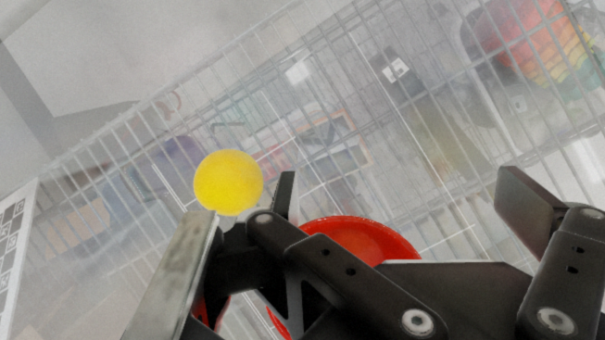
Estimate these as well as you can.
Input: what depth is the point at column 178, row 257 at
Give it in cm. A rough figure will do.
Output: approx. 10 centimetres
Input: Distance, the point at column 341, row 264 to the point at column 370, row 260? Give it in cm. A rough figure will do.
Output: approx. 32 centimetres
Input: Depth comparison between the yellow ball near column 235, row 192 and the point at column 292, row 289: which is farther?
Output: the yellow ball near column 235, row 192
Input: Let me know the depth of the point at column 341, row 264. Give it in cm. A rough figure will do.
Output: approx. 9 centimetres
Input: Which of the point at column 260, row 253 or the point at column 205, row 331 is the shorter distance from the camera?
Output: the point at column 205, row 331
